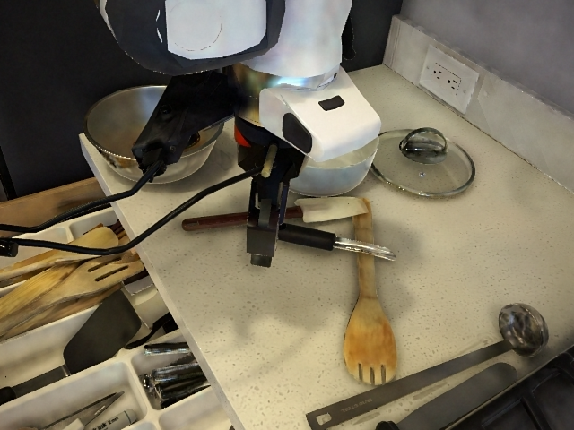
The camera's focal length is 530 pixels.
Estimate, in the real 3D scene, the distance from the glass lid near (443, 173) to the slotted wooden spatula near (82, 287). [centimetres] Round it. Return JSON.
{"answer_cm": 55}
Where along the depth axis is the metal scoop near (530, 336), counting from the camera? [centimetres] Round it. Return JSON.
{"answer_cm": 61}
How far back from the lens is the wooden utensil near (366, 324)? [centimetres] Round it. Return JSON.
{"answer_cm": 61}
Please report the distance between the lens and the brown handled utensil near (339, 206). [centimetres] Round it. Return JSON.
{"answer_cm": 75}
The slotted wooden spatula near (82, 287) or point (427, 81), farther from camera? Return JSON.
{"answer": "point (427, 81)"}
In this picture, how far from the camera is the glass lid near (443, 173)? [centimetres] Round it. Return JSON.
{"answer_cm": 81}
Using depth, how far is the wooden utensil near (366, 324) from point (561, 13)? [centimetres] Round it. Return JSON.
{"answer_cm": 56}
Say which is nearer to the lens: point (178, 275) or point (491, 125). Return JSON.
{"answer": "point (178, 275)"}
